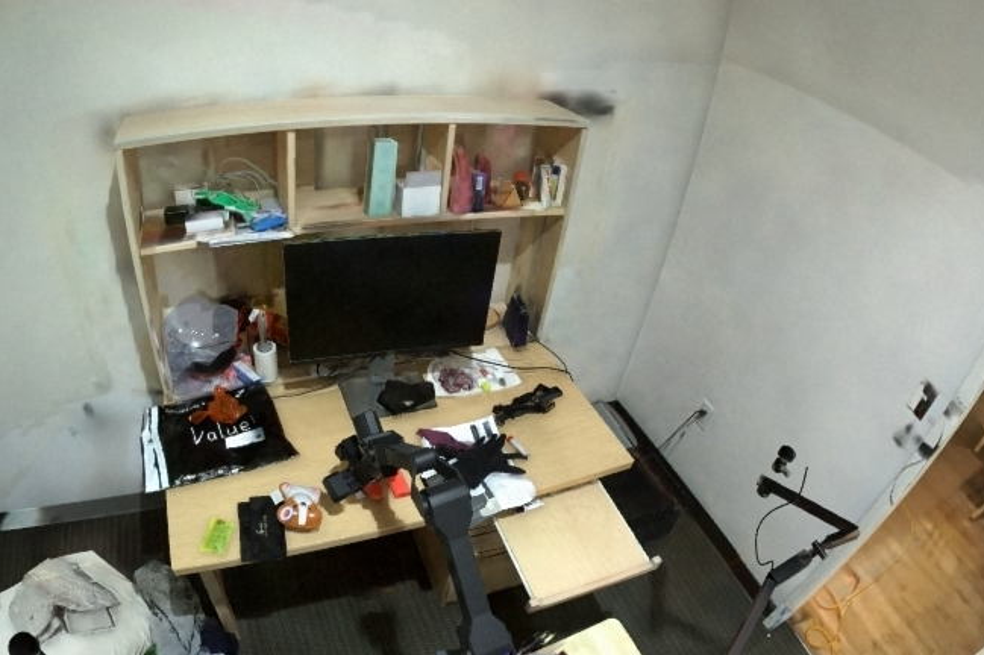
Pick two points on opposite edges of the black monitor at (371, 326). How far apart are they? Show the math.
Physical size: about 52.8 cm
Edges: (288, 331), (486, 320)
Size in the image = sqrt((486 - 288)^2 + (331 - 320)^2) = 198 px
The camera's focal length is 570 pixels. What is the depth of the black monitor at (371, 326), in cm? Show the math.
Distance from the camera = focal length * physical size / size in the image = 570 * 52.8 / 198 = 152.0 cm
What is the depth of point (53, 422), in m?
1.72
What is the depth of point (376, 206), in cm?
141.6
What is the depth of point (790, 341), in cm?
166.5
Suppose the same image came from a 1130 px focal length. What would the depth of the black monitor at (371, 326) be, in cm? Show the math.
Distance from the camera = focal length * physical size / size in the image = 1130 * 52.8 / 198 = 301.3 cm
